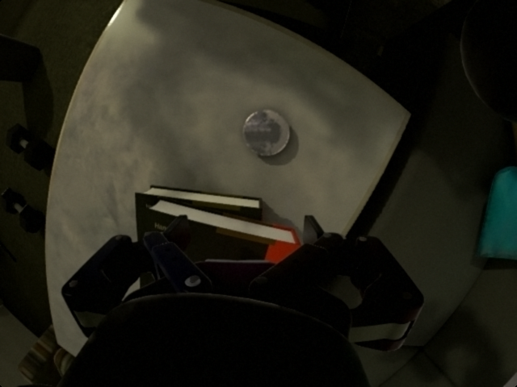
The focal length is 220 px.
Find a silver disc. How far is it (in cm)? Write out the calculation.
Pixel: (262, 140)
Edges: (242, 132), (288, 132)
Size in the image = 288 − 242 = 46 px
Actual size ≈ 6.3 cm
Depth = focal length × actual size / size in the image = 220 × 6.3 / 46 = 30.1 cm
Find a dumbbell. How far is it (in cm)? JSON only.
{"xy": [12, 205], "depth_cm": 67.6}
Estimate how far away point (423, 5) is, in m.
0.57
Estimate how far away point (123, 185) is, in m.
0.32
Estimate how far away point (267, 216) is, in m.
0.33
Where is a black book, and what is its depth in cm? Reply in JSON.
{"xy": [245, 209], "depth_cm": 24.0}
